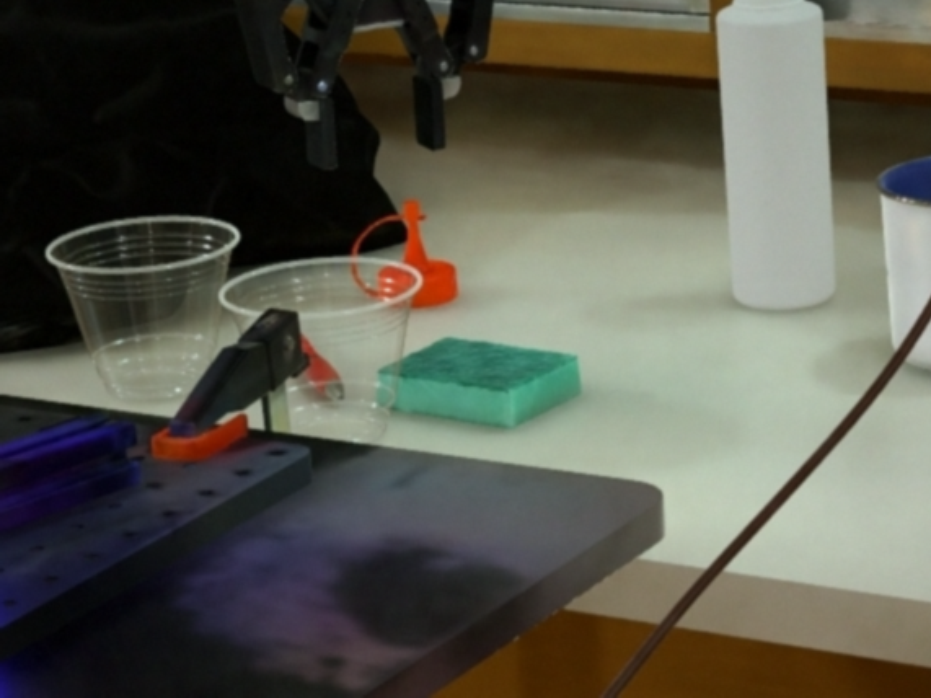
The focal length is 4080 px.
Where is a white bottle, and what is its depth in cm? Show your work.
Location: (762, 103)
Opposite edges: (723, 143), (828, 138)
Size in the image = √((828 − 723)² + (143 − 138)²) = 105 px
Actual size ≈ 5.3 cm
Depth = focal length × actual size / size in the image = 4080 × 5.3 / 105 = 205.9 cm
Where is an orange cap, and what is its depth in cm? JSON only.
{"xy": [441, 286], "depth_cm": 212.9}
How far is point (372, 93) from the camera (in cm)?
260.4
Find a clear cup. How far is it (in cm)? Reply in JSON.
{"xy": [168, 265], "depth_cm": 196.6}
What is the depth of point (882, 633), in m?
1.69
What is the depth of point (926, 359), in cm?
195.9
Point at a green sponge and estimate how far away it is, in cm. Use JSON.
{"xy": [507, 387], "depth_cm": 192.0}
